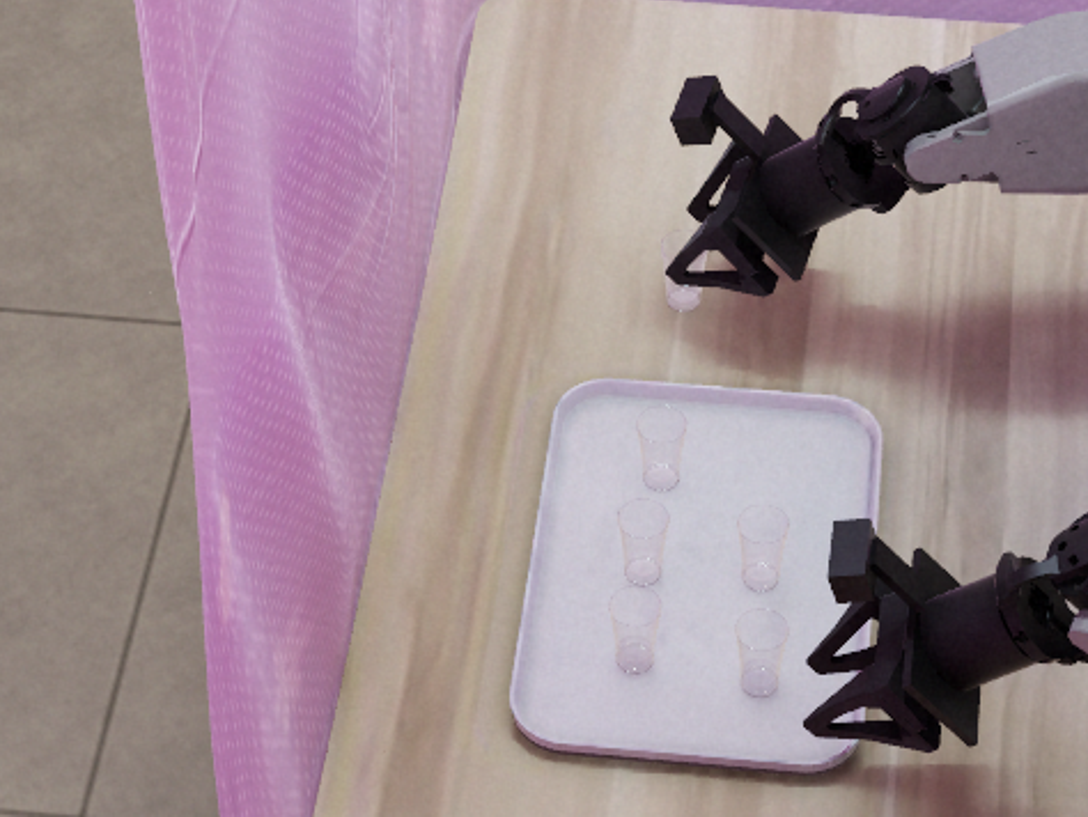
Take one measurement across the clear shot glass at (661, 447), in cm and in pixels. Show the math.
Actual span ≈ 5.7 cm
Opposite edges: (661, 406), (661, 490)
Apparent span = 490 - 406 = 84 px
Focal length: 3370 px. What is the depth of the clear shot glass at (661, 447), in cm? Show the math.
Distance = focal length * actual span / apparent span = 3370 * 5.7 / 84 = 228.7 cm
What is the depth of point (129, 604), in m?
3.126
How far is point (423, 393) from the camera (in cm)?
230.3
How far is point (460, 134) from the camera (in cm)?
248.4
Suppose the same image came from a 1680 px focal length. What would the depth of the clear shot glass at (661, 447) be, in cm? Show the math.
Distance = focal length * actual span / apparent span = 1680 * 5.7 / 84 = 114.0 cm
